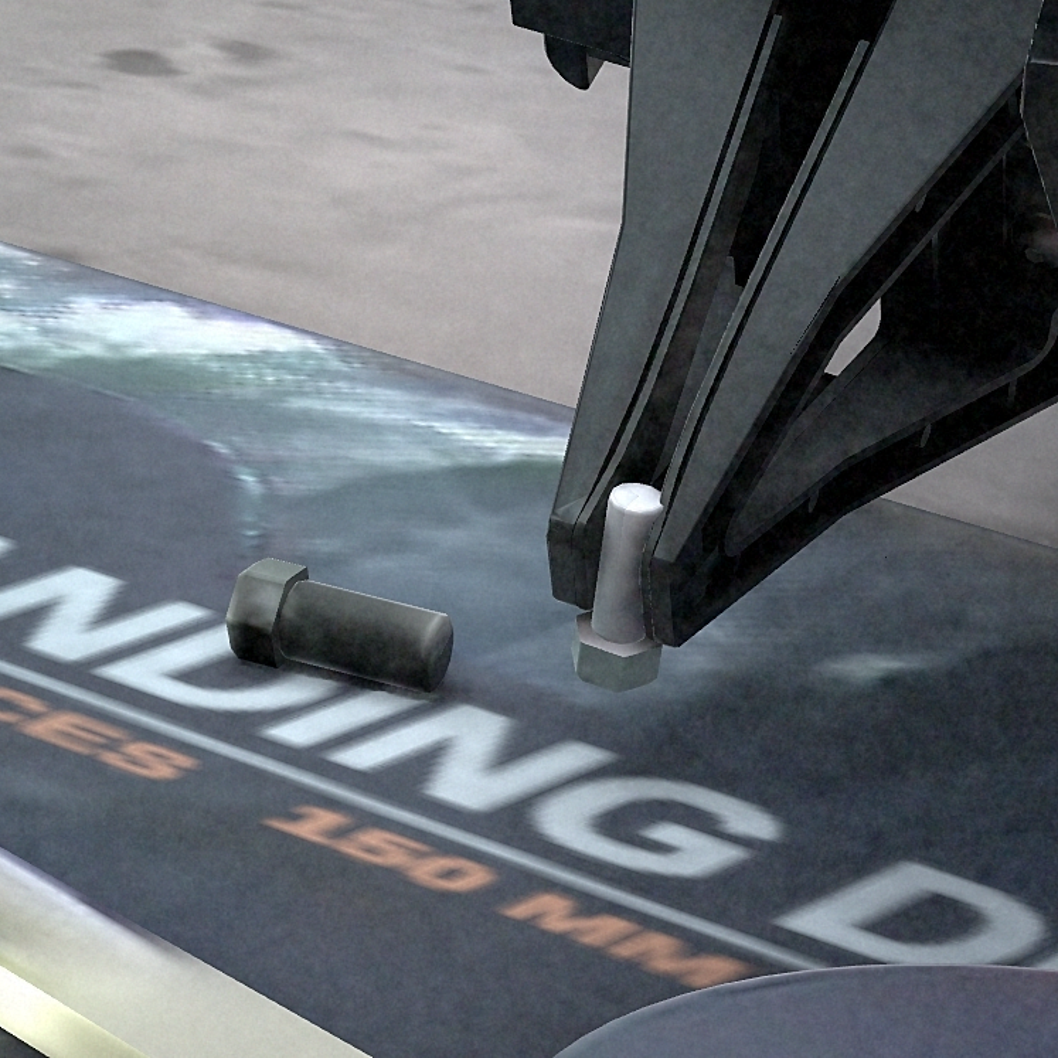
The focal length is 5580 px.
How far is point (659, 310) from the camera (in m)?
0.58
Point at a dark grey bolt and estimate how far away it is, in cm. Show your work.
Position in the image: (306, 622)
Edges: (229, 602), (450, 657)
Apparent span = sqrt((450 - 229)^2 + (657 - 602)^2) = 228 px
Physical span ≈ 2.5 cm
Depth = focal length * physical span / apparent span = 5580 * 2.5 / 228 = 61.2 cm
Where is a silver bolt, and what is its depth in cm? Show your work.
Position in the image: (601, 636)
Edges: (610, 691), (640, 484)
Apparent span = sqrt((640 - 610)^2 + (691 - 484)^2) = 209 px
Physical span ≈ 2.2 cm
Depth = focal length * physical span / apparent span = 5580 * 2.2 / 209 = 58.7 cm
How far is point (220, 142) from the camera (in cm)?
84.2
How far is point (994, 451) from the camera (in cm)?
72.6
